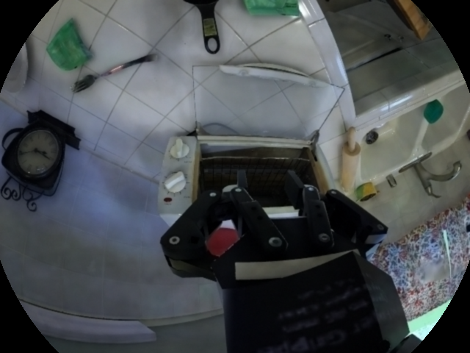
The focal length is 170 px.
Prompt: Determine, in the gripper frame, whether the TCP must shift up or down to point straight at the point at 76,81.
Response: Up

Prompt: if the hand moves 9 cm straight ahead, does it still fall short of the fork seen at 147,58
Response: Yes

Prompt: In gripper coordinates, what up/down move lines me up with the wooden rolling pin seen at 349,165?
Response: Down: 9.0 cm

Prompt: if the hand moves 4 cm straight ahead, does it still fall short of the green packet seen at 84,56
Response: Yes

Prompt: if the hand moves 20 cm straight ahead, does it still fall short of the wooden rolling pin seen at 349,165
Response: Yes

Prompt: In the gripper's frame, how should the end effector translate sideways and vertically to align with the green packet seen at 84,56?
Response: Left: 29.6 cm, then up: 19.6 cm

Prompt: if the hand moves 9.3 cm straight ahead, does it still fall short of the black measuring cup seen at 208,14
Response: No

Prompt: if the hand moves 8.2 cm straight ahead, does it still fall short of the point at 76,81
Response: Yes

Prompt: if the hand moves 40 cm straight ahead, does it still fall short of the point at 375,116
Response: No

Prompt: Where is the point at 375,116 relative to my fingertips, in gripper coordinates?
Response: Right: 36.0 cm, then up: 7.7 cm, then forward: 22.5 cm

